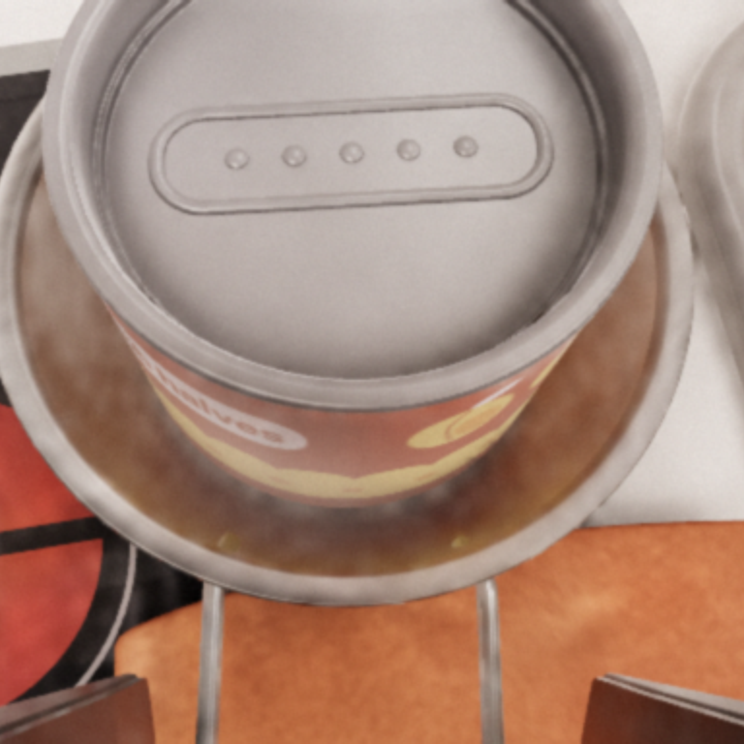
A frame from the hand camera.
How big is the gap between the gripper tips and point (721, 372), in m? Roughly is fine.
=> 0.09
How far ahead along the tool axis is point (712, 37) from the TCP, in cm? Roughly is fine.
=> 11
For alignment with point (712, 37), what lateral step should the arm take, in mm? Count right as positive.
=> 68
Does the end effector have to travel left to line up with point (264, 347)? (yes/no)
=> Yes.
